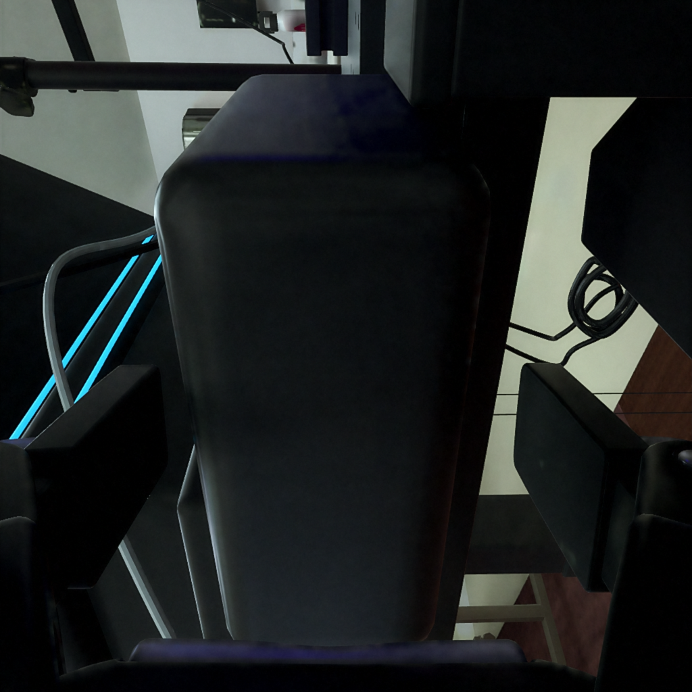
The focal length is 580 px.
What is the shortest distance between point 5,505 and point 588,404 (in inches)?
3.03

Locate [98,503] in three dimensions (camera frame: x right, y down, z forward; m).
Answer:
(-0.035, 0.022, 0.082)

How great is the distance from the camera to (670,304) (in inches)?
8.93

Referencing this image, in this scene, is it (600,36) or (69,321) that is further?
(69,321)

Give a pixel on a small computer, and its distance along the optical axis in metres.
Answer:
(343,411), 0.097 metres

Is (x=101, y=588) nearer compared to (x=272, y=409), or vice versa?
(x=272, y=409)

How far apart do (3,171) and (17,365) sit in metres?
0.249

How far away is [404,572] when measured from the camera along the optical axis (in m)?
0.119

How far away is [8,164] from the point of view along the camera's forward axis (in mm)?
499

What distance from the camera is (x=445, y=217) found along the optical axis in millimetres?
80

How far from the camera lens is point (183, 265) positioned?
8.3 cm

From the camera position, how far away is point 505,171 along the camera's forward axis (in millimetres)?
113

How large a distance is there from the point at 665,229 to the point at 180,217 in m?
0.185

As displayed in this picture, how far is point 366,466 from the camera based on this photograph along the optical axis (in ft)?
0.339

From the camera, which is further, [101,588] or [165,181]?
[101,588]

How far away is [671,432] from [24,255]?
1.467 m

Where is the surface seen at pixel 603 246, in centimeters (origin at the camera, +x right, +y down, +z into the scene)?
(10.9, -4.2, 24.6)

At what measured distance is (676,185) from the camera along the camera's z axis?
199mm
